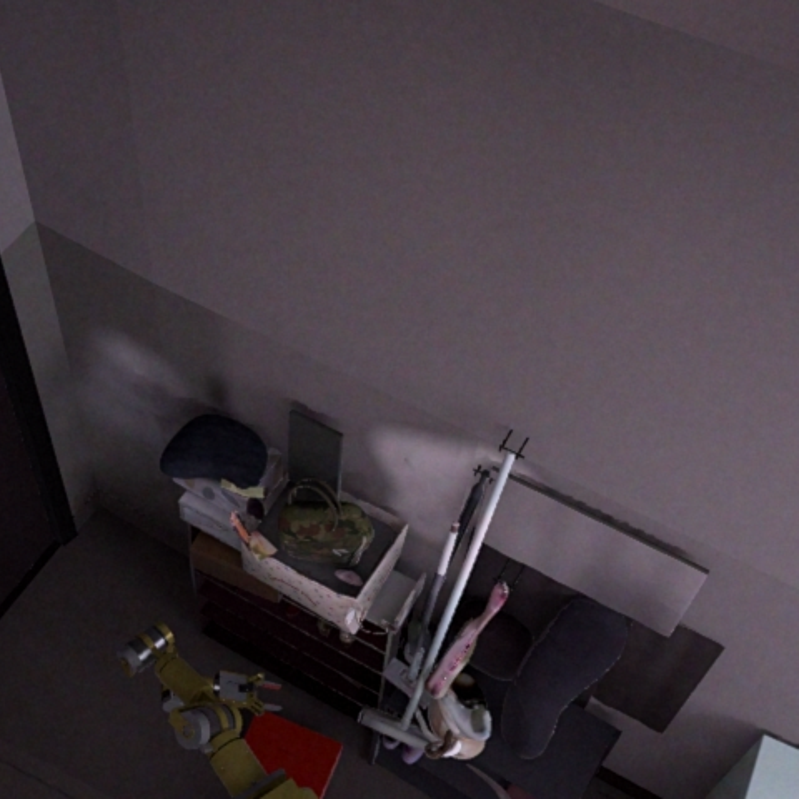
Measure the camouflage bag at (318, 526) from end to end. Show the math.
Actual size ≈ 25.6 cm
Opposite edges: (285, 504), (360, 554)
Size in the image = √((360 - 285)² + (554 - 504)²) = 90 px
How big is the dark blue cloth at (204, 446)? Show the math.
Actual size ≈ 28.3 cm
Opposite edges: (170, 441), (267, 457)
Size in the image = √((267 - 170)² + (457 - 441)²) = 98 px
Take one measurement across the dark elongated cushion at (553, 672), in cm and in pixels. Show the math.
Actual size ≈ 17.8 cm
Opposite edges: (527, 651), (580, 694)
Size in the image = √((580 - 527)² + (694 - 651)²) = 68 px
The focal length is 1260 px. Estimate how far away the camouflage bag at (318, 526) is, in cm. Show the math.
Depth = focal length · actual size / size in the image = 1260 · 25.6 / 90 = 358.4 cm
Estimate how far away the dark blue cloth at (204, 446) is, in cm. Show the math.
Depth = focal length · actual size / size in the image = 1260 · 28.3 / 98 = 363.9 cm
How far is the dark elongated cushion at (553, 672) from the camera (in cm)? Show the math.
Depth = focal length · actual size / size in the image = 1260 · 17.8 / 68 = 329.8 cm
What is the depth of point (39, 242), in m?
3.569
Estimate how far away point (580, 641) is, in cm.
335.9
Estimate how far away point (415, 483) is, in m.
3.413
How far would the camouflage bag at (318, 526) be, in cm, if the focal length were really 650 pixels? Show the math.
Depth = focal length · actual size / size in the image = 650 · 25.6 / 90 = 184.9 cm
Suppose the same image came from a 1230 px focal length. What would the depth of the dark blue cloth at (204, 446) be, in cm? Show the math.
Depth = focal length · actual size / size in the image = 1230 · 28.3 / 98 = 355.2 cm
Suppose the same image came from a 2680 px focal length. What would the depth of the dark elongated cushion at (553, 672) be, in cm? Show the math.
Depth = focal length · actual size / size in the image = 2680 · 17.8 / 68 = 701.5 cm
